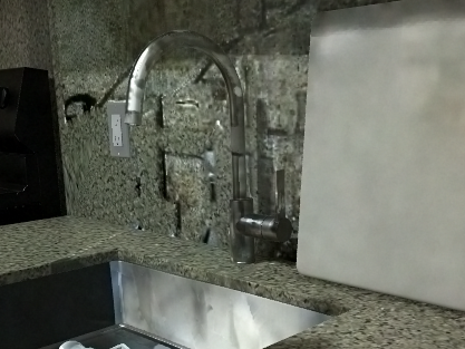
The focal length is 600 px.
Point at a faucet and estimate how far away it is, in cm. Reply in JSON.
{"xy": [252, 223], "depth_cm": 94.6}
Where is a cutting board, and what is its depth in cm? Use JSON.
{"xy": [413, 104], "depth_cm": 76.0}
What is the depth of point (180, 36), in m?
0.836
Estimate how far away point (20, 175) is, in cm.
139.2
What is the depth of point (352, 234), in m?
0.834
